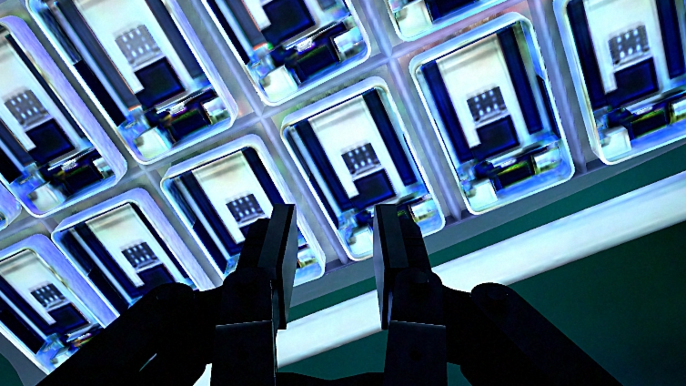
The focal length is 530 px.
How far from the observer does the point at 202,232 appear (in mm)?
352

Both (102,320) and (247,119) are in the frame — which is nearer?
(247,119)

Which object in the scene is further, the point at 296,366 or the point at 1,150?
the point at 296,366

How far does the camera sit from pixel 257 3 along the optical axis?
29.0cm

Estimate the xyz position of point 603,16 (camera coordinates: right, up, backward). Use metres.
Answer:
(0.145, 0.098, -0.293)

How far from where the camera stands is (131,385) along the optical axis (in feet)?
0.371

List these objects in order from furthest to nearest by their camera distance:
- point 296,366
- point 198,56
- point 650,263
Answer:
point 296,366 > point 650,263 > point 198,56

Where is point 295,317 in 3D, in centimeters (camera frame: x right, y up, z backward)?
(-3.9, -10.2, -43.5)

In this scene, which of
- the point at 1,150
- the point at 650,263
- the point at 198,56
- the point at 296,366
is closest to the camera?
the point at 198,56

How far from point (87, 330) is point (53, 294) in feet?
0.121

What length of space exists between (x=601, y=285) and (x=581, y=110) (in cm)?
18.9

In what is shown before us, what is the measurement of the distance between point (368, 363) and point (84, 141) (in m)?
0.303

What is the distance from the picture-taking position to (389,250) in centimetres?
14.7

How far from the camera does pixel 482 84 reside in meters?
0.312

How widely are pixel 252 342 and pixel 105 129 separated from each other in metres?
0.264

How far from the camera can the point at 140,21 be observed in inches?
11.60

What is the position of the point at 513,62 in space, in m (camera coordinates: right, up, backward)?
(0.098, 0.075, -0.305)

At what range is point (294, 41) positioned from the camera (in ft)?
0.983

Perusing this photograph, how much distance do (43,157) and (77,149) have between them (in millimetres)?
23

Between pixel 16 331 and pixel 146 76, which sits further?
pixel 16 331

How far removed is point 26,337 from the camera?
394mm

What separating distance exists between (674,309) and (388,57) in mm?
346

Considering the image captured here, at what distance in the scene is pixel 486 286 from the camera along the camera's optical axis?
0.132m
